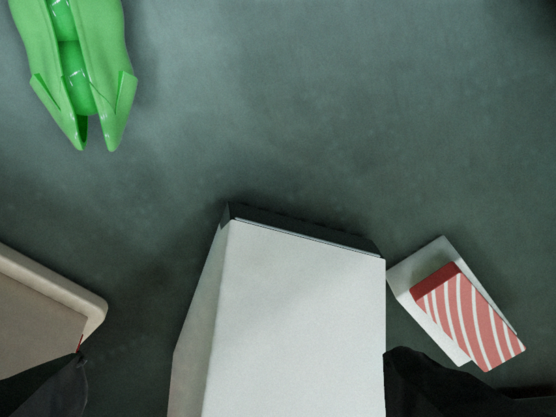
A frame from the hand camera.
How far does the red white striped block at pixel column 495, row 337 sit from the toy pea pod at pixel column 98, row 27 (centimetres)? Round it. Digits only.
Answer:
22
What's the depth to the toy pea pod at pixel column 98, row 27 (centimetres)? Round it. Digits only.
Answer:
14
Identify whichever of the spot at pixel column 205, row 56 and the red white striped block at pixel column 495, row 337 lies farther from the camera.
Answer:
red white striped block at pixel column 495, row 337
Tell me the distance from the viewpoint to the spot at pixel column 405, row 287. In centimetres, please. Round it. Digits only.
Answer:
21
Q: distance between the spot at pixel column 481, row 17 and the spot at pixel column 205, row 56 (centimetres)? Round it. Digits only.
Answer:
11
So how far away from us is the spot at pixel column 418, row 115 in this picture (centimetres)? Round it. Digits only.
Answer:
19
Measured from the camera, is the spot at pixel column 481, row 17 farther than the spot at pixel column 110, row 245? Write 1 for yes and 0 for no.
Answer:
0
